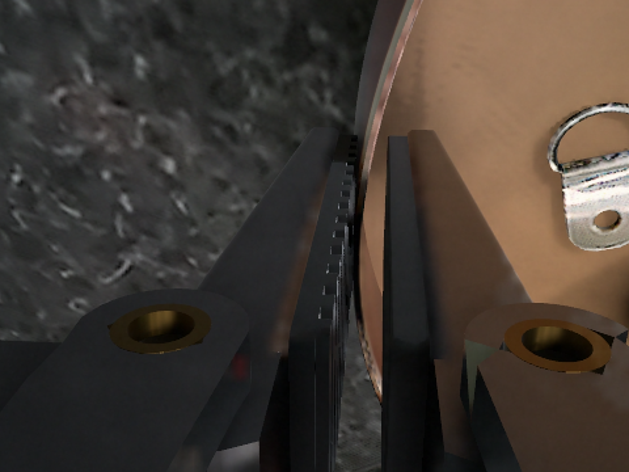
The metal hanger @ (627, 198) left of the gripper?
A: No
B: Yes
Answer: A
